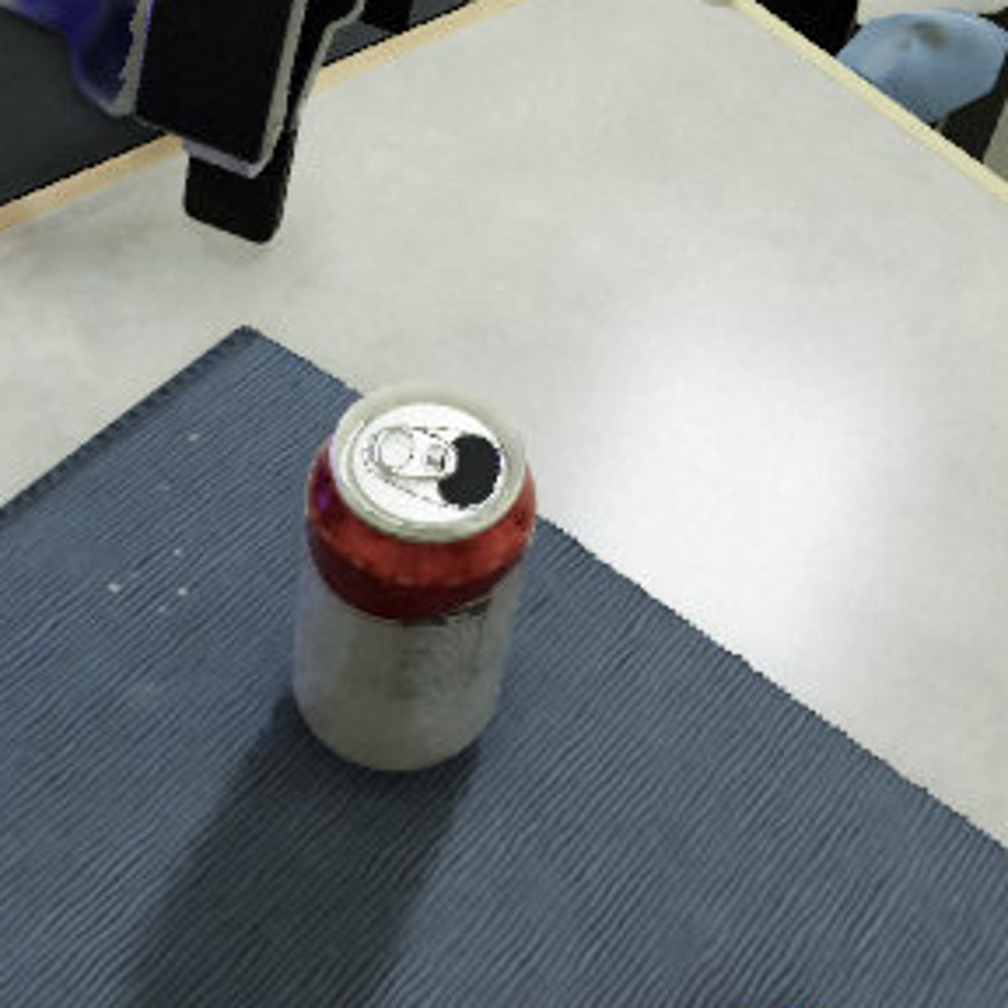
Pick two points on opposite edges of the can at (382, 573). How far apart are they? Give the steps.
Physical size ≈ 6.0 cm
Edges: (301, 567), (520, 584)
Apparent size = √((520 − 301)² + (584 − 567)²) = 220 px
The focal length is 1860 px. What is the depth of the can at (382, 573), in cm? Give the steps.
Distance = focal length × physical size ÷ apparent size = 1860 × 6.0 ÷ 220 = 50.7 cm
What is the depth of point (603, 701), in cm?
58.9
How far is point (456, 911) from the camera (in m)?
0.532
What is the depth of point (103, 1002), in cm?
50.0
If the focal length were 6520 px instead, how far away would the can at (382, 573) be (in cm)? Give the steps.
Distance = focal length × physical size ÷ apparent size = 6520 × 6.0 ÷ 220 = 177.8 cm
